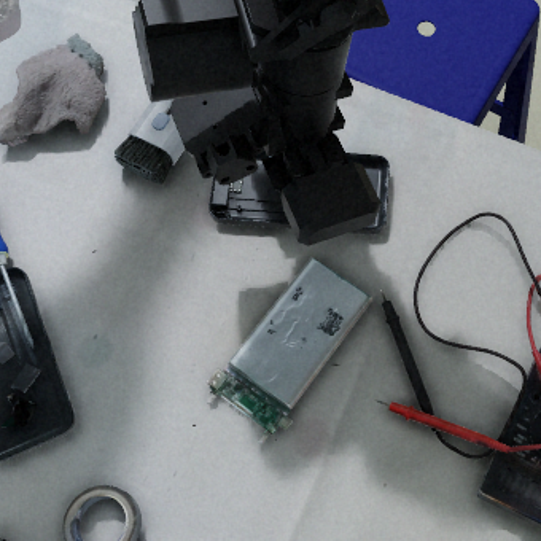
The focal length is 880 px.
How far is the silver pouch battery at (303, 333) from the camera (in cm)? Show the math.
True size ≈ 12.9 cm
Edge pixels: (242, 412), (345, 280)
Size in the image = √((345 - 242)² + (412 - 280)²) = 167 px
Distance from the camera = focal length × true size / size in the image = 880 × 12.9 / 167 = 68.0 cm
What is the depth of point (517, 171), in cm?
76.5
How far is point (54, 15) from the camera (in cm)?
79.5
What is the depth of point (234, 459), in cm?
65.5
